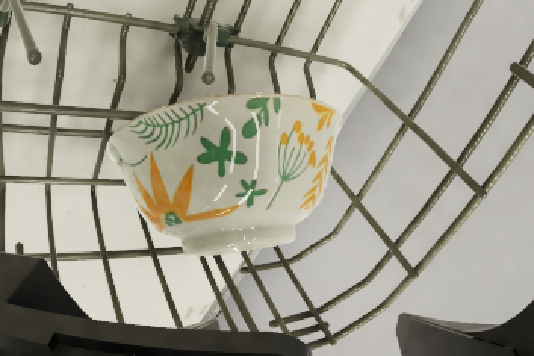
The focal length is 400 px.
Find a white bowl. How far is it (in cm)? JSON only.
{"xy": [263, 150], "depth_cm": 15.7}
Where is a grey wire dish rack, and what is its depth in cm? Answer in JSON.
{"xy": [6, 3], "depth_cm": 11.1}
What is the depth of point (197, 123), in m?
0.150
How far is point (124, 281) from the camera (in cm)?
34.4
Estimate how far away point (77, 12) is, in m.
0.153
